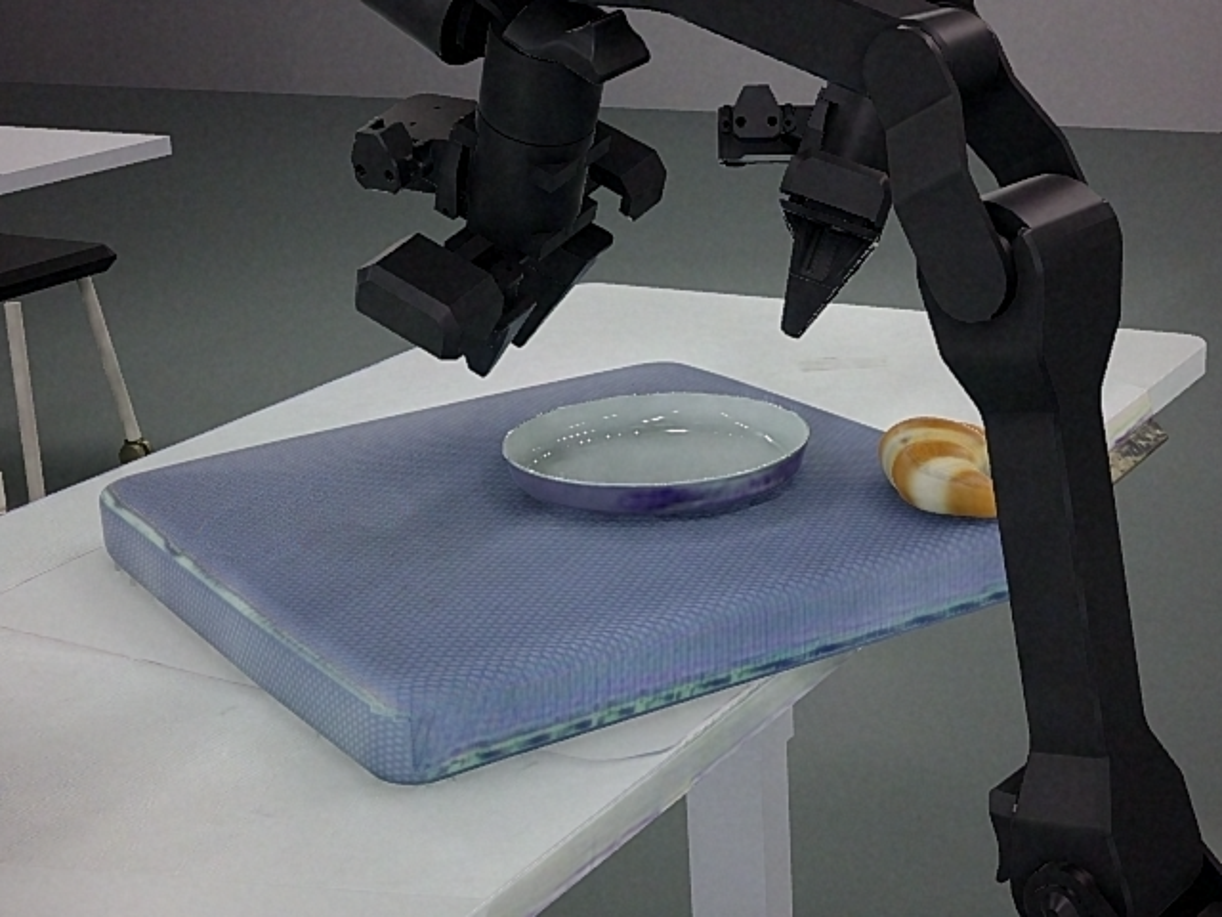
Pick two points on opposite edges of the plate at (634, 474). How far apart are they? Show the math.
True size ≈ 18.3 cm
Edge pixels: (504, 454), (803, 454)
Apparent size = 803 − 504 = 299 px
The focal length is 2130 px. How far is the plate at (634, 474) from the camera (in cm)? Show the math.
Distance from the camera = focal length × true size / apparent size = 2130 × 18.3 / 299 = 130.4 cm
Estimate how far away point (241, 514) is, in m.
1.236
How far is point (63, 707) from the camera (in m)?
1.113
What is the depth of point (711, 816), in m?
1.965
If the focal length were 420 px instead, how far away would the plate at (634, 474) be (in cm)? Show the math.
Distance from the camera = focal length × true size / apparent size = 420 × 18.3 / 299 = 25.7 cm
